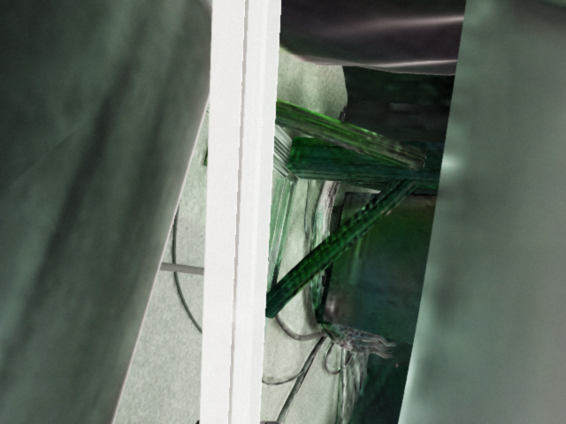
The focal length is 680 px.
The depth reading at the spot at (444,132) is 159 cm.
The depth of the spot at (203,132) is 129 cm.
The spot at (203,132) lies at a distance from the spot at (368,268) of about 67 cm.
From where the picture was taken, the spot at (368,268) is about 176 cm away.
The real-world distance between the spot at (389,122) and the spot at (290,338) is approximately 59 cm.
